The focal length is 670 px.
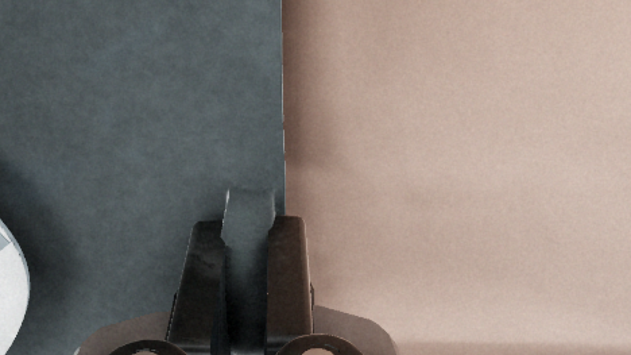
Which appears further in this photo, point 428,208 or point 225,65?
point 428,208

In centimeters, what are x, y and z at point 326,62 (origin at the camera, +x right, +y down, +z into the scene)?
(0.2, -2.1, 11.9)

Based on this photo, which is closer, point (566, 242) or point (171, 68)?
point (171, 68)

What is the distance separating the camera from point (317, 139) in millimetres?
125

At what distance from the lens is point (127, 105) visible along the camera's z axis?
114mm

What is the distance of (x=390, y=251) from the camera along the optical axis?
0.443 ft

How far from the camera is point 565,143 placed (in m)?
0.126

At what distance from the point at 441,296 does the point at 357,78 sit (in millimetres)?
50

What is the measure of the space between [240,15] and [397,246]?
0.184 feet

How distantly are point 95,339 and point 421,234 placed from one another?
0.067 meters

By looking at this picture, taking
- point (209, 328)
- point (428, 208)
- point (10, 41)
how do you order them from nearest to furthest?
point (209, 328) → point (10, 41) → point (428, 208)

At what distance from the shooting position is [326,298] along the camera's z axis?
0.457 ft

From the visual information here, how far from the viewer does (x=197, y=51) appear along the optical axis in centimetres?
11.0

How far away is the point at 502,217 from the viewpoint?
0.132 m

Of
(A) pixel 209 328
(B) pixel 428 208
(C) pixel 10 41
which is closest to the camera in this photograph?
(A) pixel 209 328

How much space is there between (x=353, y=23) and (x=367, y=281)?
53 mm

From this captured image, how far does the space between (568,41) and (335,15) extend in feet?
0.135

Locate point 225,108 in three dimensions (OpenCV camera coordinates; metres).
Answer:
(-0.015, -0.012, 0.113)

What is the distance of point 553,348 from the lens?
0.144 meters

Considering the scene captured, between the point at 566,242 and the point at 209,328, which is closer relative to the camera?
the point at 209,328

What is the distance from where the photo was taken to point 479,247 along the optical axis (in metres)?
0.135

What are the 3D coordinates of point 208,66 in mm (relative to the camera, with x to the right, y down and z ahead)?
(-18, -19, 111)

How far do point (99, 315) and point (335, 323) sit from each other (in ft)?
0.194
